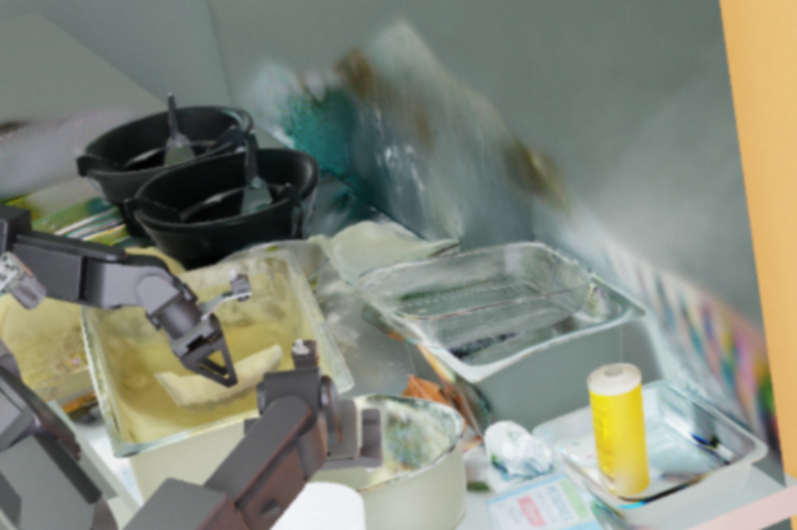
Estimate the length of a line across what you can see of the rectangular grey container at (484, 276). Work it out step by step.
True span ~ 30.8 cm
Edge pixels: (362, 316), (590, 274)
Span in the image = sqrt((590 - 362)**2 + (316 - 274)**2) = 232 px
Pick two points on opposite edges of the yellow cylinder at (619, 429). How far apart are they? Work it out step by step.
True span ~ 6.2 cm
Edge pixels: (594, 432), (645, 427)
Span in the image = sqrt((645 - 594)**2 + (432 - 427)**2) = 51 px
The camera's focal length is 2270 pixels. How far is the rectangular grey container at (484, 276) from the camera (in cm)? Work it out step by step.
Depth = focal length * true span / span in the image = 2270 * 30.8 / 232 = 301.4 cm
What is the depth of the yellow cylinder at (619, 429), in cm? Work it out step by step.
Depth = focal length * true span / span in the image = 2270 * 6.2 / 51 = 276.0 cm
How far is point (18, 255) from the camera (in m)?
3.026
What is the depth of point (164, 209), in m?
3.629
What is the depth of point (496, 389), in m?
2.883
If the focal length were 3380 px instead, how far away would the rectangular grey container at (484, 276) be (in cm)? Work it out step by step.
Depth = focal length * true span / span in the image = 3380 * 30.8 / 232 = 448.7 cm
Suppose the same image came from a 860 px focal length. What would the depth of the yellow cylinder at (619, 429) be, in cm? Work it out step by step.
Depth = focal length * true span / span in the image = 860 * 6.2 / 51 = 104.5 cm
